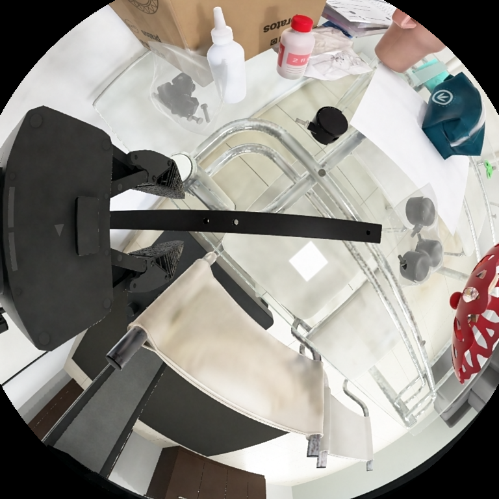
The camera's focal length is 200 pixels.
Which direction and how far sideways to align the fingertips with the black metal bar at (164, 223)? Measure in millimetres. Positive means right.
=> -30
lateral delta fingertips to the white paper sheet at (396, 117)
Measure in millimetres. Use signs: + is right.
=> +306
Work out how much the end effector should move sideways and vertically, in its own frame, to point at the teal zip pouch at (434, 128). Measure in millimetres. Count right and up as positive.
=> +379, +173
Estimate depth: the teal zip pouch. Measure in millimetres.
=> 174
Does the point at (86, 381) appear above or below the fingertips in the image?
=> below
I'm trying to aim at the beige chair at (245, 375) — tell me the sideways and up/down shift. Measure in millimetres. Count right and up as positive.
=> +64, -228
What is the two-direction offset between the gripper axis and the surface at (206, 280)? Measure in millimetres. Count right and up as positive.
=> -14, -102
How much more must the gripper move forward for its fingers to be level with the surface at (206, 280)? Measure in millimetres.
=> 115
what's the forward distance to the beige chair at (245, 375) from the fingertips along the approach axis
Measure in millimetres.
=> 32
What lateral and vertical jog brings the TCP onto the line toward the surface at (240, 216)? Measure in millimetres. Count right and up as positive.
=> +60, +2
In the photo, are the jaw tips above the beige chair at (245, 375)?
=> yes
